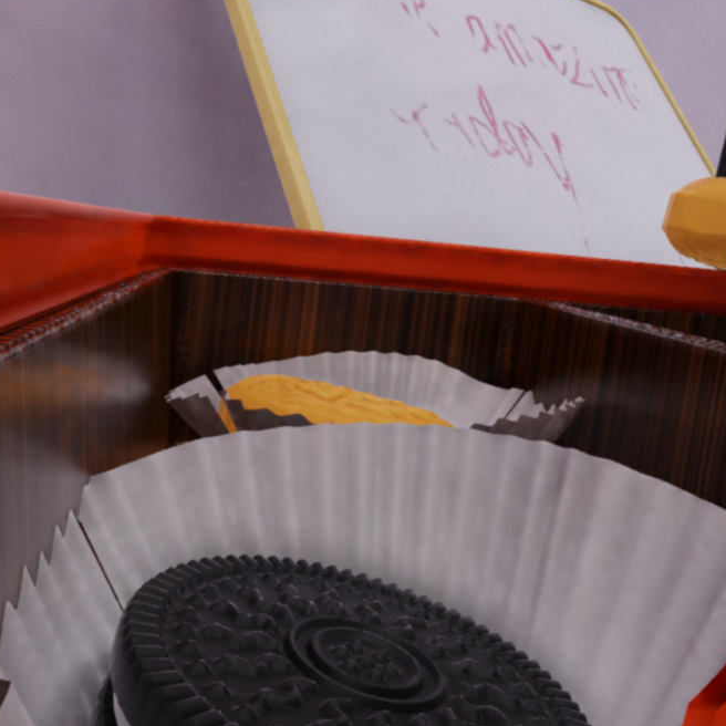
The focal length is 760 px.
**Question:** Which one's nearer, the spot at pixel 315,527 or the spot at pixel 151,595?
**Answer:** The spot at pixel 151,595.

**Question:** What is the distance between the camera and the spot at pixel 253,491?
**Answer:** 0.106 metres.

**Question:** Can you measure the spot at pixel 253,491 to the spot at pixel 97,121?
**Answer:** 0.306 metres.

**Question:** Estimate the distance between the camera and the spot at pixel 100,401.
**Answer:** 0.105 metres.

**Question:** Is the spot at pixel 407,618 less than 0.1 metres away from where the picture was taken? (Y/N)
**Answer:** Y.

